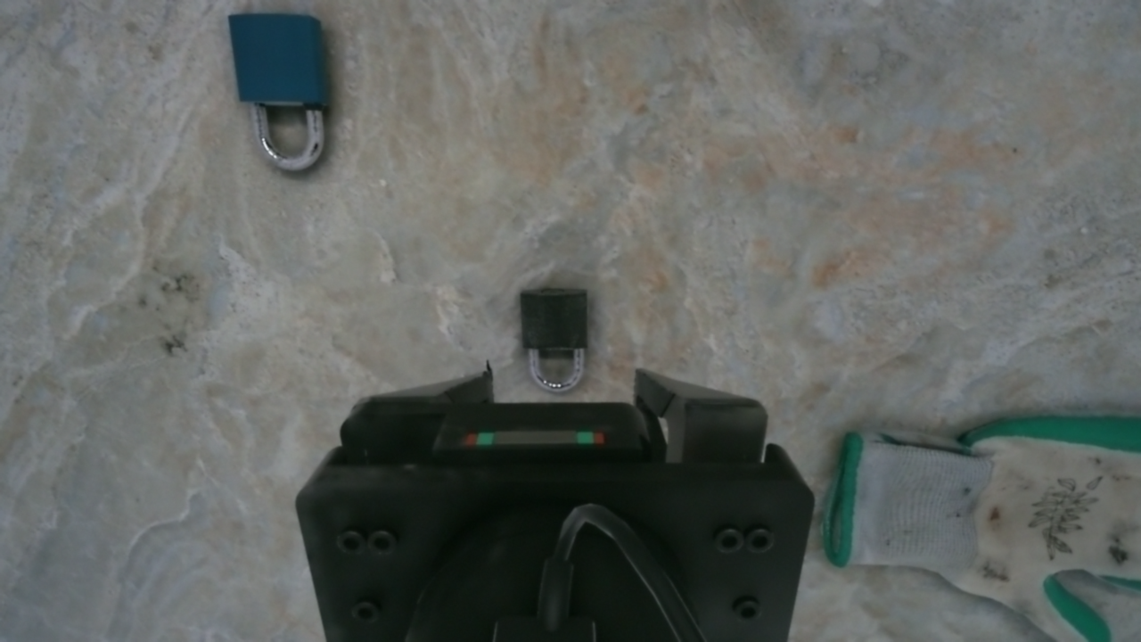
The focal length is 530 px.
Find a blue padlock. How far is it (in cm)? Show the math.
Location: (280, 45)
Opposite edges: (238, 94), (326, 86)
Apparent size = sqrt((326 - 238)^2 + (94 - 86)^2) = 88 px
Actual size ≈ 3.8 cm
Distance from the camera = focal length * actual size / apparent size = 530 * 3.8 / 88 = 22.9 cm
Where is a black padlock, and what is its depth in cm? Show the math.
Location: (539, 308)
Opposite edges: (554, 288), (554, 391)
Apparent size = 391 - 288 = 103 px
Actual size ≈ 5.1 cm
Distance from the camera = focal length * actual size / apparent size = 530 * 5.1 / 103 = 26.2 cm
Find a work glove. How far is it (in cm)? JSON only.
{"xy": [1081, 489], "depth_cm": 25.7}
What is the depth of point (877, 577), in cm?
29.2
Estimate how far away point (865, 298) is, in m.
0.253
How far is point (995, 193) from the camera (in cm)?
23.8
